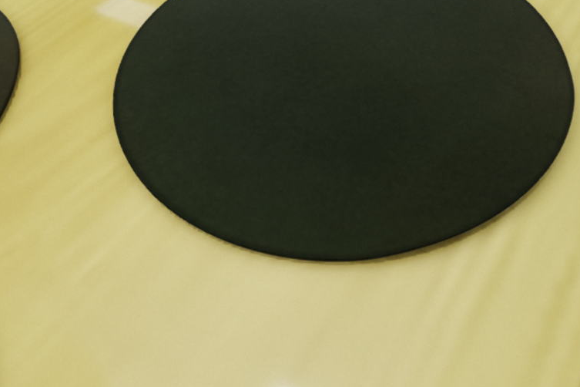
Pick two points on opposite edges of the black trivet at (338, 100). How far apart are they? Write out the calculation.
Actual size ≈ 17.4 cm
Edge pixels: (112, 100), (574, 100)
Size in the image = 574 - 112 = 462 px
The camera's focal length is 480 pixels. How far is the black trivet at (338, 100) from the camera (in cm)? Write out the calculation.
Depth = focal length × actual size / size in the image = 480 × 17.4 / 462 = 18.1 cm
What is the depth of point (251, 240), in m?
0.15
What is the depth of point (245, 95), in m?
0.19
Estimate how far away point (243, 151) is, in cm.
17.1
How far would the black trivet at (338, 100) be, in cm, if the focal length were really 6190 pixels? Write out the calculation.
Depth = focal length × actual size / size in the image = 6190 × 17.4 / 462 = 233.1 cm
